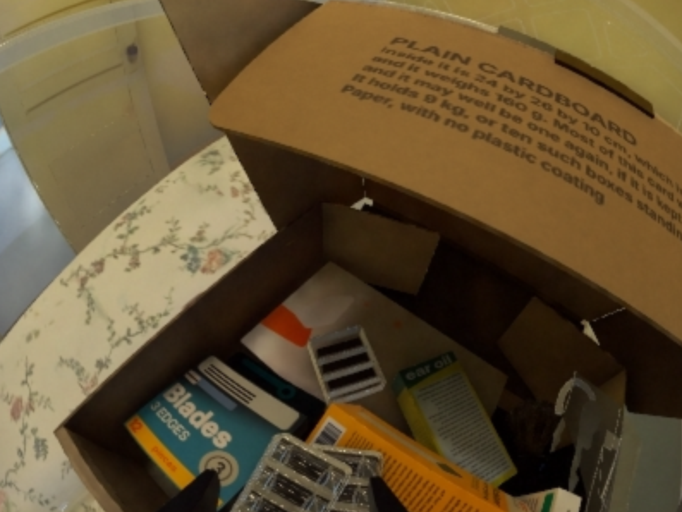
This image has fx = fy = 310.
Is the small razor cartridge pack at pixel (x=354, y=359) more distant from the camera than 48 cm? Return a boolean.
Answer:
False
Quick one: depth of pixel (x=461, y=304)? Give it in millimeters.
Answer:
Roughly 285 mm
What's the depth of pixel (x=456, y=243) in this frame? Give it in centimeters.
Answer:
Roughly 29.8 cm
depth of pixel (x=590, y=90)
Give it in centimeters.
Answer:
Roughly 8.1 cm
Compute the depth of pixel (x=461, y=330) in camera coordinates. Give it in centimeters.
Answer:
Roughly 27.7 cm
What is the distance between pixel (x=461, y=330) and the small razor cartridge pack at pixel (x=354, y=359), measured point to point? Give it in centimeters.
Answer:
Roughly 12.4 cm
